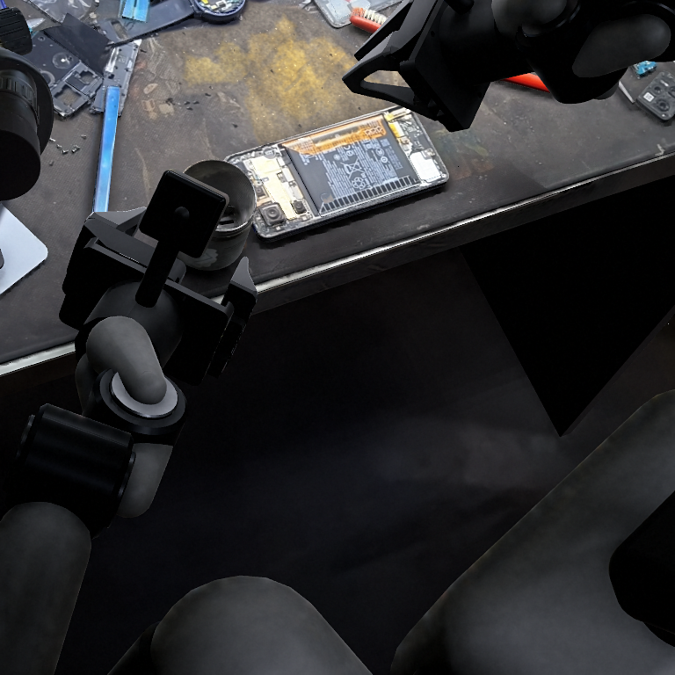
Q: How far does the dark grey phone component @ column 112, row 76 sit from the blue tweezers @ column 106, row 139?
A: 0.06 m
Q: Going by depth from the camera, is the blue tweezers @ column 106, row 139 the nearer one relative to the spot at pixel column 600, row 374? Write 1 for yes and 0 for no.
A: 1
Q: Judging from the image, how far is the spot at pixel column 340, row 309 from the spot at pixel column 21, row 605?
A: 1.42 m
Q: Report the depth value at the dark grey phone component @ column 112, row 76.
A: 1.30 m
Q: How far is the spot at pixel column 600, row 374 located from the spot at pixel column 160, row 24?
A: 1.01 m
